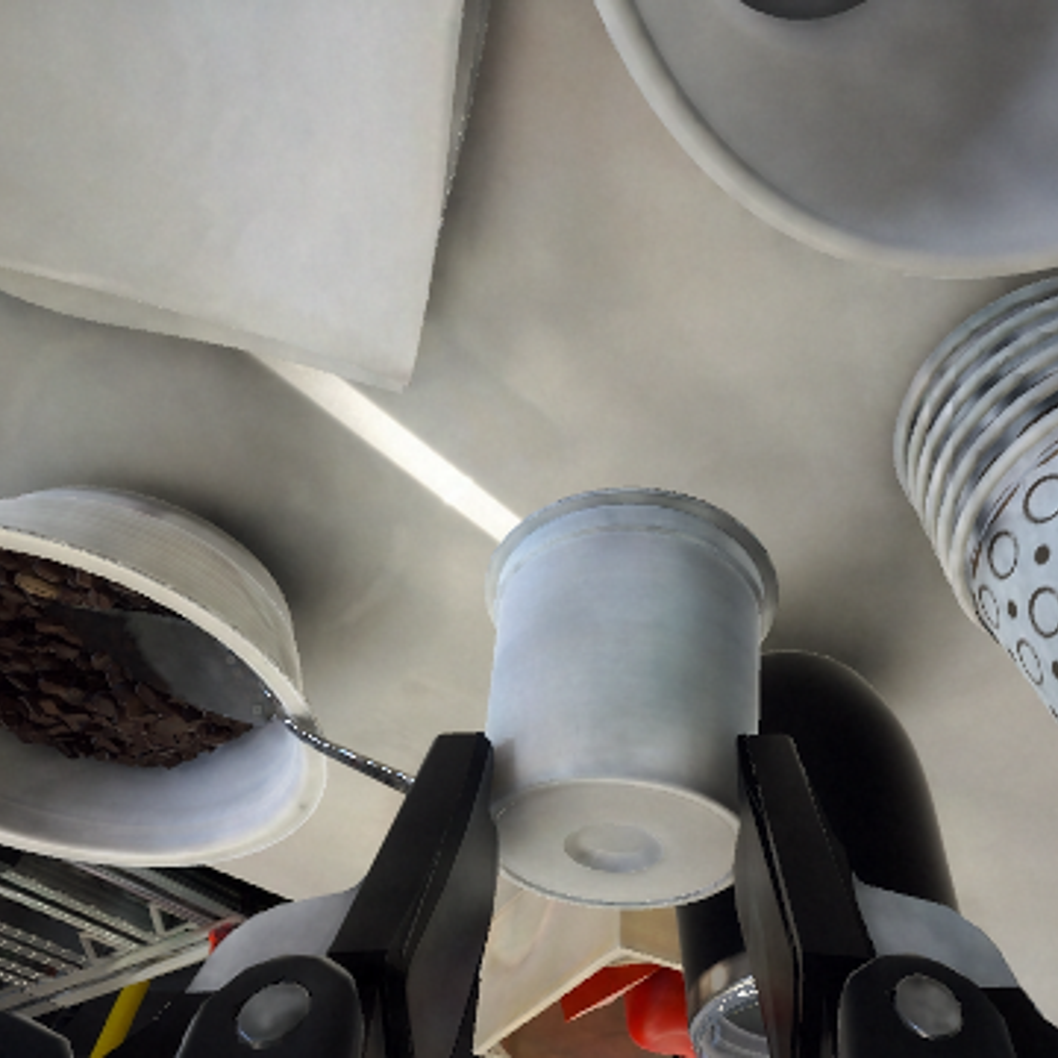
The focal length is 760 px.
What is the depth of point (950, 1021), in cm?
5.4
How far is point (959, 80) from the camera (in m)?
0.12
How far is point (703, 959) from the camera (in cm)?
20.5
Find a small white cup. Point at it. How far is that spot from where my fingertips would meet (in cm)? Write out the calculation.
Where the fingertips would meet: pixel (616, 800), depth ~ 10.2 cm
Small white cup: pixel (683, 618), depth ~ 10.6 cm
Forward = object depth - fingertip depth = 10.6 - 10.2 = 0.4 cm
Right of the fingertips ~ 0.9 cm
Down from the fingertips ~ -2.4 cm
Distance = sqrt(forward**2 + right**2 + down**2) = sqrt(0.4**2 + 0.9**2 + (-2.4)**2) = 2.6 cm
